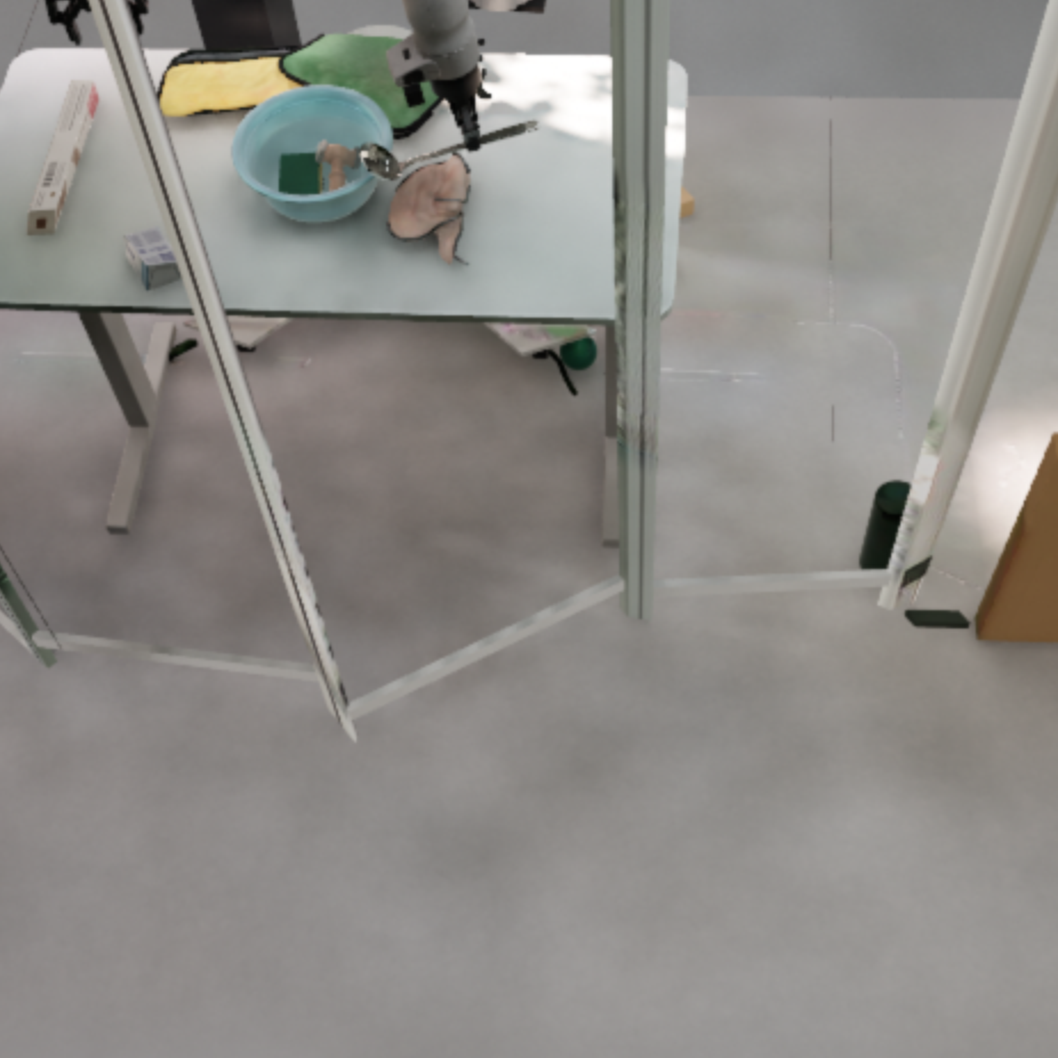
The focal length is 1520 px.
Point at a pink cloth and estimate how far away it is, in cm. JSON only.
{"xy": [435, 204], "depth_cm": 245.2}
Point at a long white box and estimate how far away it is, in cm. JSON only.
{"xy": [78, 113], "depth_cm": 256.2}
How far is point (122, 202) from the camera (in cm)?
251.4
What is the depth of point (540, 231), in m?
2.448
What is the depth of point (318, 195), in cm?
237.3
